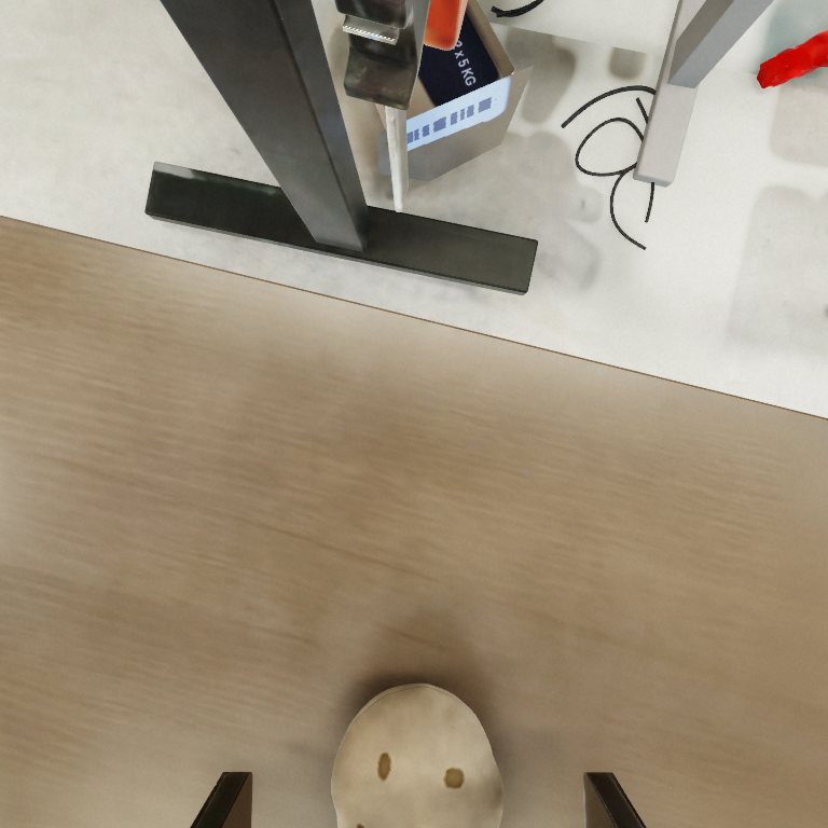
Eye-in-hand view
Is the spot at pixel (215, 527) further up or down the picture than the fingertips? up
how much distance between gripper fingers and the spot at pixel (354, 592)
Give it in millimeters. 54mm
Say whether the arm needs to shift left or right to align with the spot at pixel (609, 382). right
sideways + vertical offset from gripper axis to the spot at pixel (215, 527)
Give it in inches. left by 2.5in, up by 2.7in
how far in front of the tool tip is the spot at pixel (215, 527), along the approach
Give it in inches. 0.4in
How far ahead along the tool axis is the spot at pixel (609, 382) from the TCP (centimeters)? 0.6cm
